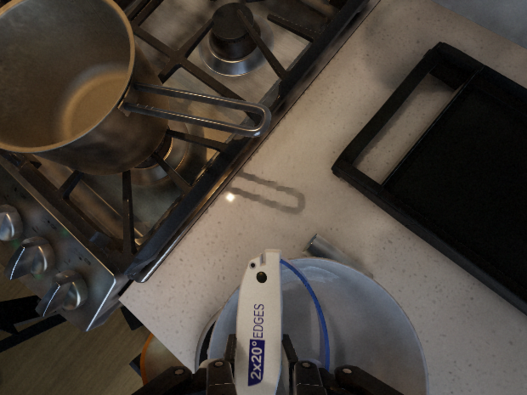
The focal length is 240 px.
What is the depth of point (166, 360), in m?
0.868
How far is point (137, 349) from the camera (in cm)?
117.1
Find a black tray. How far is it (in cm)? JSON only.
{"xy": [514, 205], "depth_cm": 28.5}
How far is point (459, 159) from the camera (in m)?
0.300
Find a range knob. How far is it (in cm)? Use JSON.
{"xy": [0, 223], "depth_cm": 32.1}
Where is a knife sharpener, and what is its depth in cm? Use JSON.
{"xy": [265, 365], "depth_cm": 14.9}
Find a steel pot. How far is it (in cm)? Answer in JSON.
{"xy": [61, 58], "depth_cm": 29.2}
